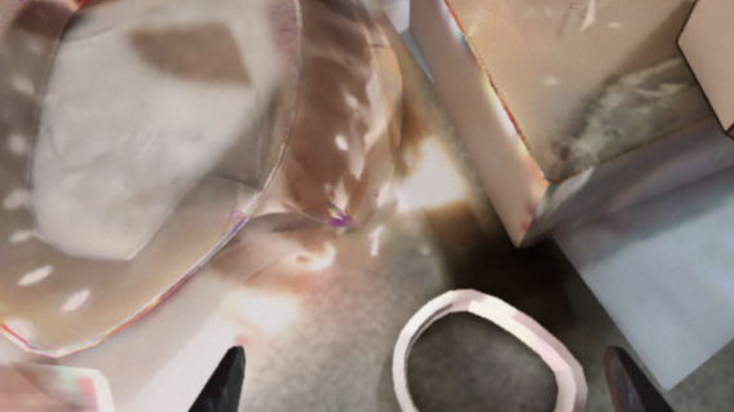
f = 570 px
(1) Must the end effector translate rightward to align with the wide brown ring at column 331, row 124?
Solution: no
(2) Does reaching the surface at column 483, row 109 mean moving the hand left or right?
Solution: It's right for the surface at column 483, row 109.
(3) how far ahead of the gripper tips is the wide brown ring along its axis
Solution: Looks like 211 millimeters.
(4) fingertips to the surface at column 483, row 109, forward component along the approach axis only?
Solution: That'd be 206 millimeters.
(5) The surface at column 576, row 32, relative to the gripper: left side or right side?
Solution: Right, that's it.
